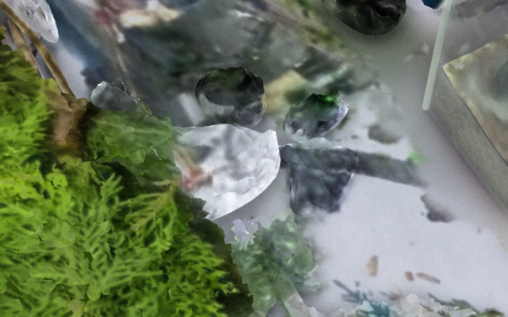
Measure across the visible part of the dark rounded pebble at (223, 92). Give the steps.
True size ≈ 3.9 cm
Endpoints: (195, 88), (265, 100)
Size in pixels = sqrt((265 - 195)^2 + (100 - 88)^2) = 71 px
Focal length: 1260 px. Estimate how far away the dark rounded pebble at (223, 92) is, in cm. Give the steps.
Depth = focal length * true size / size in pixels = 1260 * 3.9 / 71 = 69.2 cm
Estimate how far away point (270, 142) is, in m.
0.66
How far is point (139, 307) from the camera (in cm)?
56.4
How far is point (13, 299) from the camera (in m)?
0.57
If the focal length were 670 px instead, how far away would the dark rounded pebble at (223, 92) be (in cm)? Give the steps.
Depth = focal length * true size / size in pixels = 670 * 3.9 / 71 = 36.8 cm
